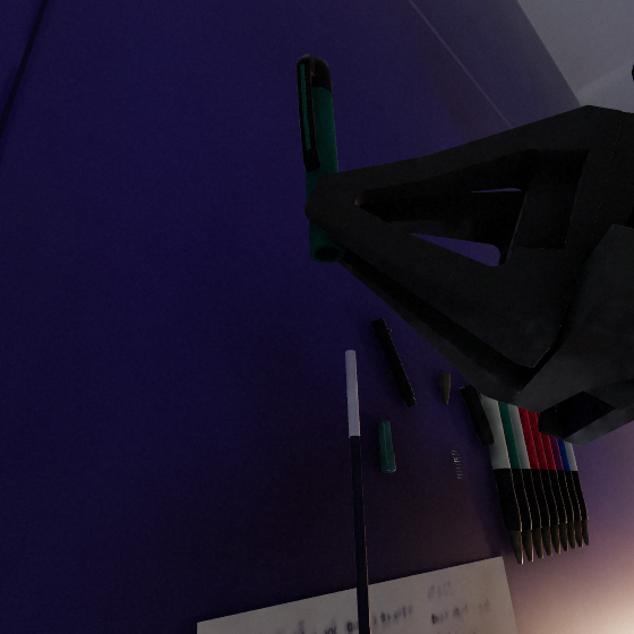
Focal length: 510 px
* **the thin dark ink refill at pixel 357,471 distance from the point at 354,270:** 6.2 cm
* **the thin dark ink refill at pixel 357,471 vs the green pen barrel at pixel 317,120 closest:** the thin dark ink refill
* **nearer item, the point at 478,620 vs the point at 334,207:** the point at 334,207
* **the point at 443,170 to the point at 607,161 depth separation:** 2.0 cm
